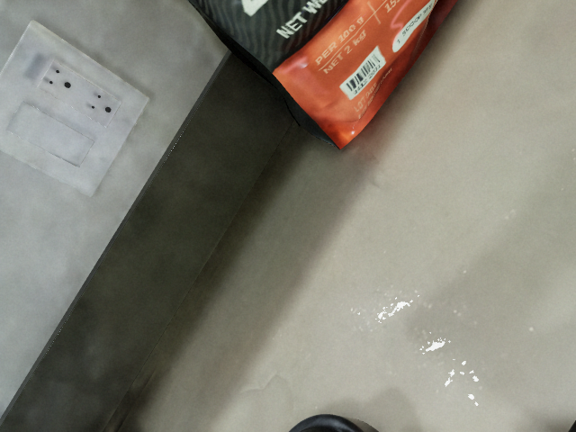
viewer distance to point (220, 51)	0.425 m.
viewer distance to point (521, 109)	0.247 m.
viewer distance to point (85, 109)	0.372 m.
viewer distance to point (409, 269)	0.254 m.
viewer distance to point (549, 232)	0.202 m.
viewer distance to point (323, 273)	0.310 m.
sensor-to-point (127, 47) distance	0.381 m.
